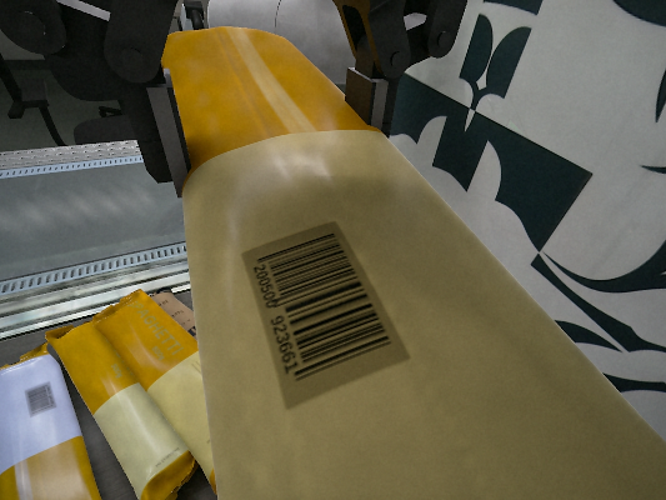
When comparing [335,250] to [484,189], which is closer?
[335,250]

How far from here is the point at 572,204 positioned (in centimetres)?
42.5

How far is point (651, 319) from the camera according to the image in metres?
0.37

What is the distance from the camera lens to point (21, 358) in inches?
17.64

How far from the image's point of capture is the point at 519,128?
466 millimetres

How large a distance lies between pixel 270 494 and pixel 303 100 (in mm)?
127

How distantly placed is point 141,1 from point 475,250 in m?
0.10

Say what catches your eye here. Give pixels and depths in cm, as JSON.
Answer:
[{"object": "yellow pasta bag", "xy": [129, 411], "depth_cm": 39.3}]

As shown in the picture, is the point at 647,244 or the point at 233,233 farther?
the point at 647,244

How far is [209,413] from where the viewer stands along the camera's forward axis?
6.3 cm

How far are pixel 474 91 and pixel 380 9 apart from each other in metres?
0.50

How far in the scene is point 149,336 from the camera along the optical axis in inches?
17.78

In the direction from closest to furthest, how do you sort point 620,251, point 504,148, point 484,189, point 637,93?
point 637,93 < point 620,251 < point 504,148 < point 484,189

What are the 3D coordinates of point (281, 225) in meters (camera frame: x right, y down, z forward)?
(-0.013, -0.006, 0.083)

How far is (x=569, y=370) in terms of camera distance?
0.06 m

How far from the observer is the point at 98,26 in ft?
0.28

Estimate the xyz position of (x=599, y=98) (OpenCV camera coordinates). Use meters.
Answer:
(0.311, -0.177, 0.368)

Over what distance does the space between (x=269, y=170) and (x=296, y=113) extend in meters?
0.04
